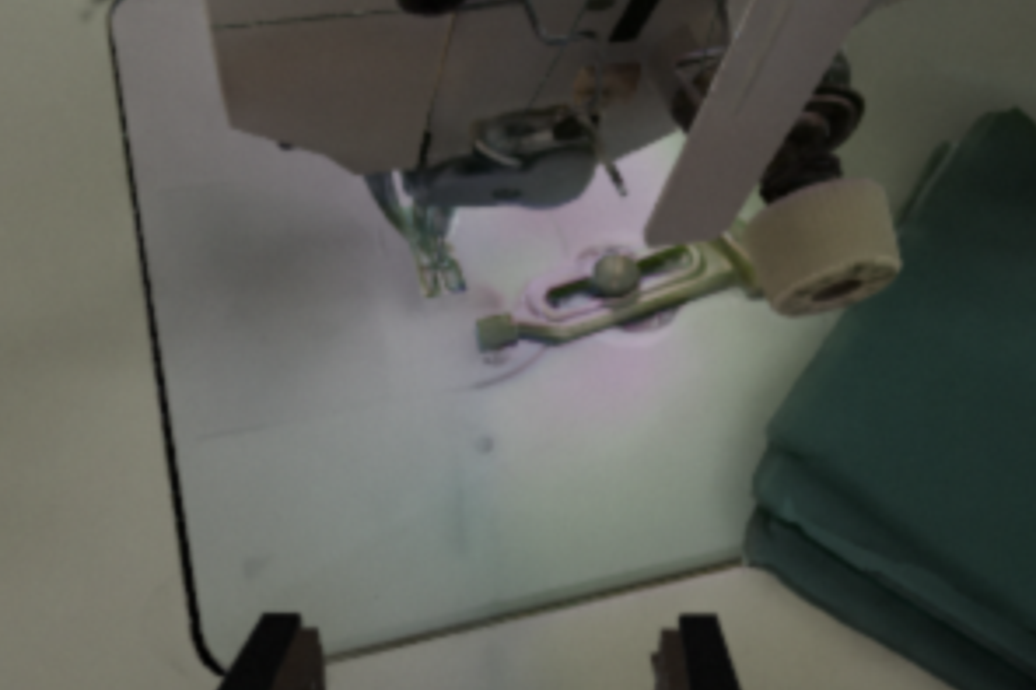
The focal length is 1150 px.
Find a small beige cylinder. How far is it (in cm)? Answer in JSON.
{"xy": [806, 274], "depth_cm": 15.1}
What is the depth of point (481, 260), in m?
0.285
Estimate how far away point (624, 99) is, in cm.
18.0
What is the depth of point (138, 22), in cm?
29.3
